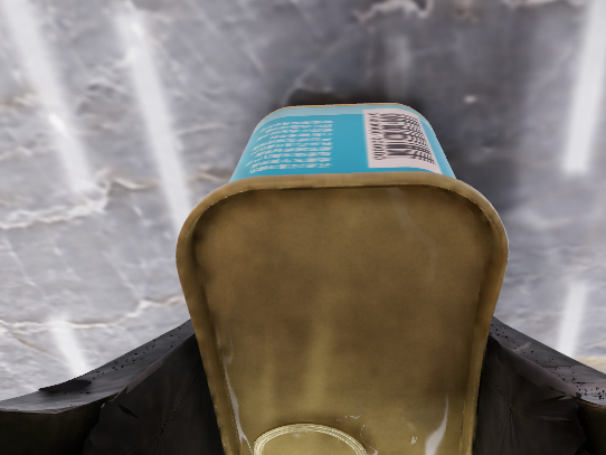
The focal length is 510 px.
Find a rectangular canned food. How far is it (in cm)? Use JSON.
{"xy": [379, 359], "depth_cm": 10.0}
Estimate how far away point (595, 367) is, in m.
0.167
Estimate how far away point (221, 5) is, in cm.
11.1
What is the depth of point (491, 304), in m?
0.087
